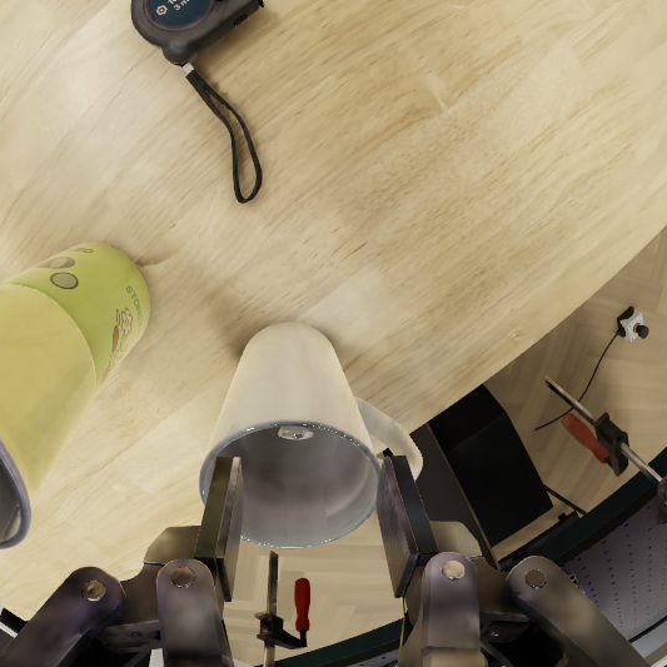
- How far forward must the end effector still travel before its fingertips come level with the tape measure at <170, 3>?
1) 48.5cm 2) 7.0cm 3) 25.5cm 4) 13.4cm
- 4
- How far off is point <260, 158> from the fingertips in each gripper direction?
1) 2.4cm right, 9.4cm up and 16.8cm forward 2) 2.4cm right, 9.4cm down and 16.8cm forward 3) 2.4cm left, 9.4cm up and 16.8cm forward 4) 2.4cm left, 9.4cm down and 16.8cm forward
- 3
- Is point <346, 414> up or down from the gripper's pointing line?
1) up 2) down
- 2
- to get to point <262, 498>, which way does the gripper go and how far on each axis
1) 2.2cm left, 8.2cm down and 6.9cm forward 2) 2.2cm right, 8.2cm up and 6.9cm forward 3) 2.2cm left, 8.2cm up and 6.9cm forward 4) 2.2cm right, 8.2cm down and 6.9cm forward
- 1
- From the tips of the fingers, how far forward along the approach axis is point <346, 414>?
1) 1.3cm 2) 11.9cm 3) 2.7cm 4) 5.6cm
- 4
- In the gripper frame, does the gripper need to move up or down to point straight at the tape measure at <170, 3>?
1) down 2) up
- 2
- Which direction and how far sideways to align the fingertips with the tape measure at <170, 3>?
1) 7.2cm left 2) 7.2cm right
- 1
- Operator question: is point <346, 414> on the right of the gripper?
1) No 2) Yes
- 2
